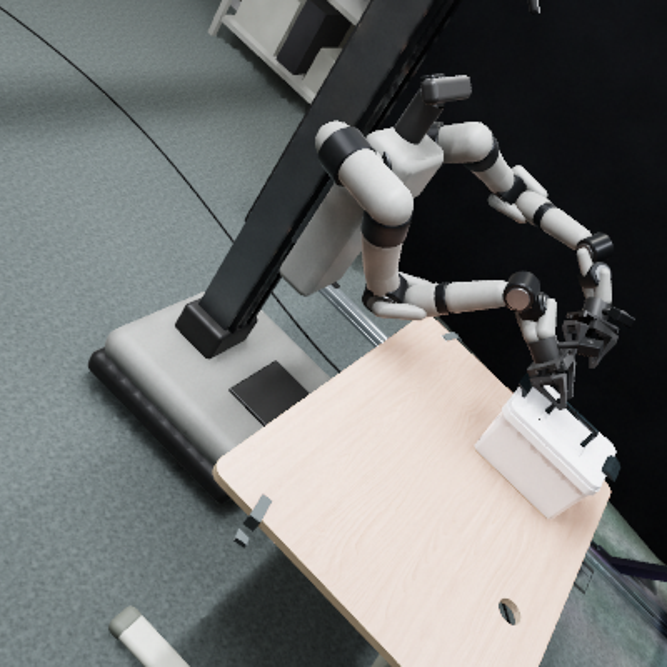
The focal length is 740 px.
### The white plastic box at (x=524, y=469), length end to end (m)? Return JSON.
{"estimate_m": 0.22}

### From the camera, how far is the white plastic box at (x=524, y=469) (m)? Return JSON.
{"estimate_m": 1.47}

